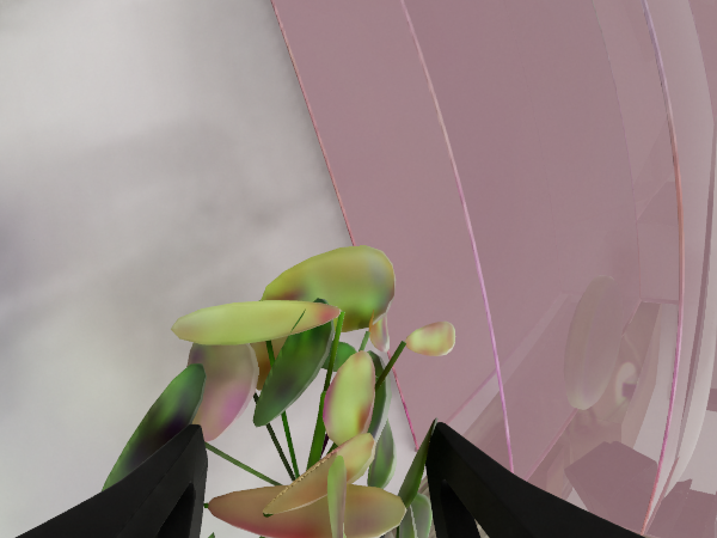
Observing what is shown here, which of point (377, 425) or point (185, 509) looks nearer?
point (185, 509)

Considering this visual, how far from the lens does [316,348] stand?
4.59 inches

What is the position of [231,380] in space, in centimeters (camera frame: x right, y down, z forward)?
(-3.5, 3.1, 11.6)

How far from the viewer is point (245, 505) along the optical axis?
93mm

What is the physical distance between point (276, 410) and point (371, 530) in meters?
0.039

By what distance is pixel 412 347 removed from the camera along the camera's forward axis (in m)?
0.111

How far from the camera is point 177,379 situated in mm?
94

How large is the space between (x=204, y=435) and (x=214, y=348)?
0.024 metres

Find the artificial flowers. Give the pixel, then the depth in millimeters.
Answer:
[279,360], 105 millimeters

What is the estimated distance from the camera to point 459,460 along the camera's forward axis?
8.4cm

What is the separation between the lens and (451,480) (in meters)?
0.088

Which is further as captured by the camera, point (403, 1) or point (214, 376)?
point (403, 1)

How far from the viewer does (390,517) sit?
95 millimetres

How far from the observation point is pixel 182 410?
9.6cm

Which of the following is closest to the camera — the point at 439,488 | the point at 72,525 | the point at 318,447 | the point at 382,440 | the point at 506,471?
the point at 72,525

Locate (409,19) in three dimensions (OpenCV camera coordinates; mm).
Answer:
(19, -84, 133)

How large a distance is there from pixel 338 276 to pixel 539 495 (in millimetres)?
81

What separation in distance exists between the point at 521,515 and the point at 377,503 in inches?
1.76
